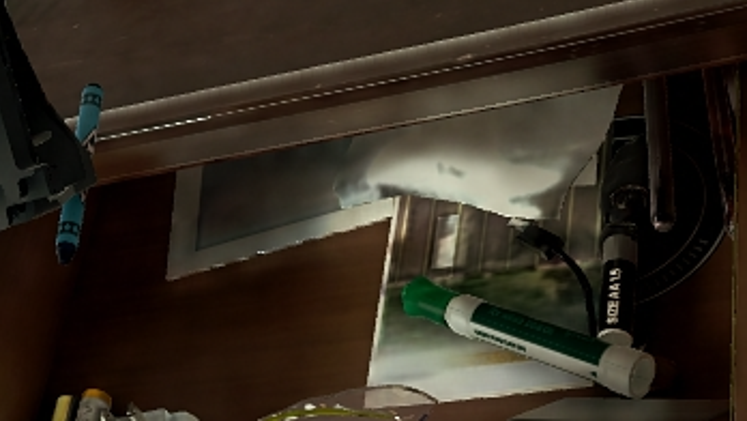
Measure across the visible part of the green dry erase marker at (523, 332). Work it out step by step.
True span ≈ 9.1 cm
Edges: (449, 305), (652, 380)
Span in pixels = √((652 - 449)² + (380 - 305)²) = 216 px
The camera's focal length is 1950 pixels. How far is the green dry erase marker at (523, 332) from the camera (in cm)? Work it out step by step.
Distance from the camera = focal length × true span / span in pixels = 1950 × 9.1 / 216 = 82.2 cm
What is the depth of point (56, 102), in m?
0.896
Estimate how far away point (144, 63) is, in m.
0.883
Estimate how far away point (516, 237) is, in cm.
83.0
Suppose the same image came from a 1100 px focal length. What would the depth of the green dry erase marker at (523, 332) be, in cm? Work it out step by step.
Distance from the camera = focal length × true span / span in pixels = 1100 × 9.1 / 216 = 46.3 cm
